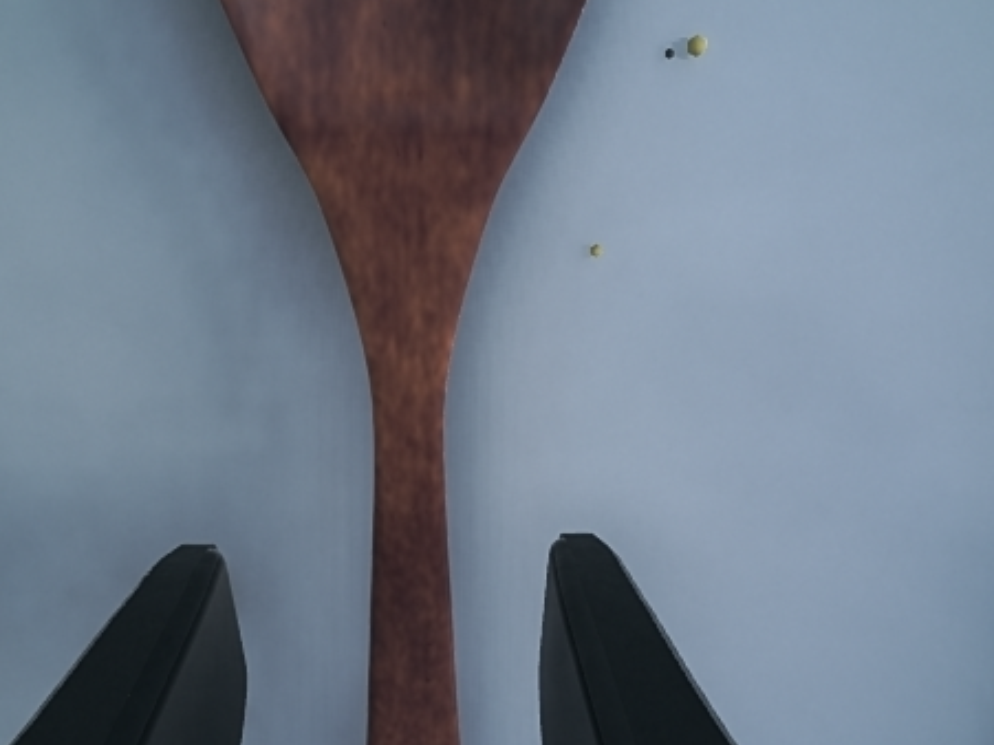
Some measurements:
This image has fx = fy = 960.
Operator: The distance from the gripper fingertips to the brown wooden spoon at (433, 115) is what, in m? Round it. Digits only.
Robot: 0.05
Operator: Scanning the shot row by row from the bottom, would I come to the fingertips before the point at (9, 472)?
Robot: yep
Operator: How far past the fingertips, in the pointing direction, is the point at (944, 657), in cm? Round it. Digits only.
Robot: 2
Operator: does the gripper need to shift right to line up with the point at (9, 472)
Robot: nope
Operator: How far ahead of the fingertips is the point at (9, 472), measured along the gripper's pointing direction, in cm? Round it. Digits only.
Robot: 3
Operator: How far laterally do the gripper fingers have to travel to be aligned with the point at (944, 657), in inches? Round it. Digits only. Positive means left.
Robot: -3
